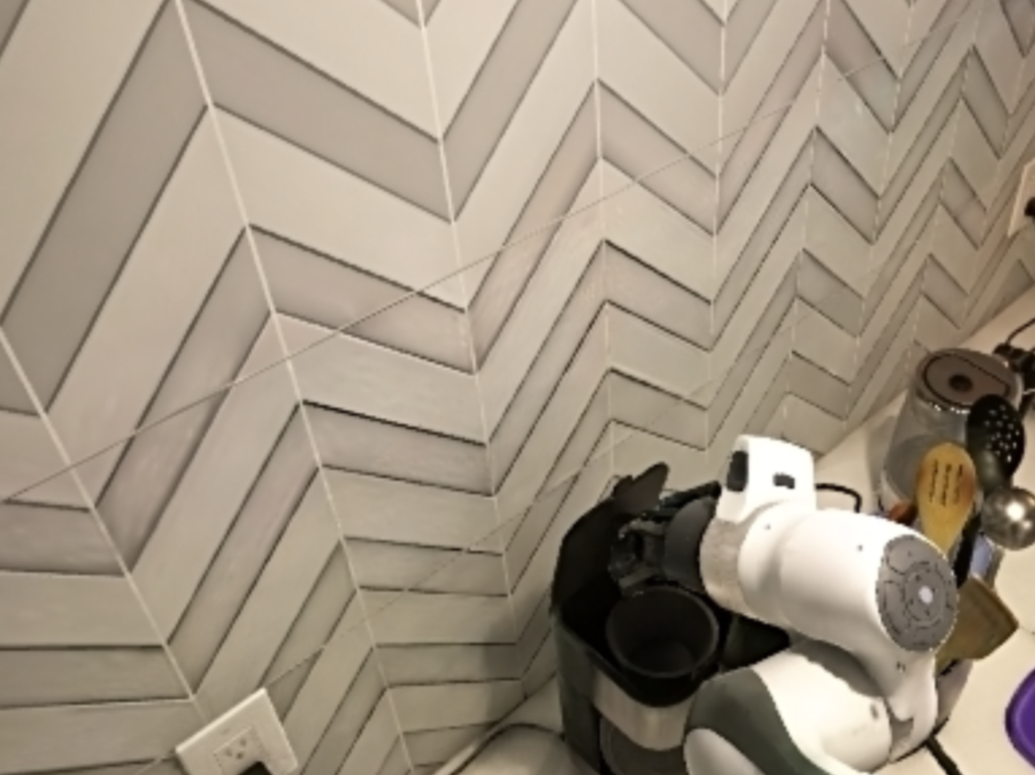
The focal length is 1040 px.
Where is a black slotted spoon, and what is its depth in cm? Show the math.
Location: (990, 468)
Edge pixels: (981, 397), (1008, 477)
Size in the image = √((1008 - 981)² + (477 - 397)²) = 84 px
Physical size ≈ 9.0 cm
Distance from the camera = focal length × physical size / size in the image = 1040 × 9.0 / 84 = 111.4 cm
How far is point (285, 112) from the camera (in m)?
0.635
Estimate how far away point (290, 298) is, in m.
0.701
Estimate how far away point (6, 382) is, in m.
0.588
